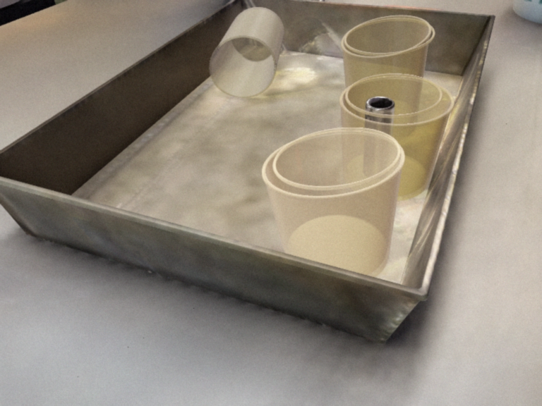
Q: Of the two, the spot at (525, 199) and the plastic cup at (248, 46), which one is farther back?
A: the plastic cup at (248, 46)
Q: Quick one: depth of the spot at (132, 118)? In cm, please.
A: roughly 40.7 cm
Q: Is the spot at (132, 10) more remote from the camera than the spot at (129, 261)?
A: yes
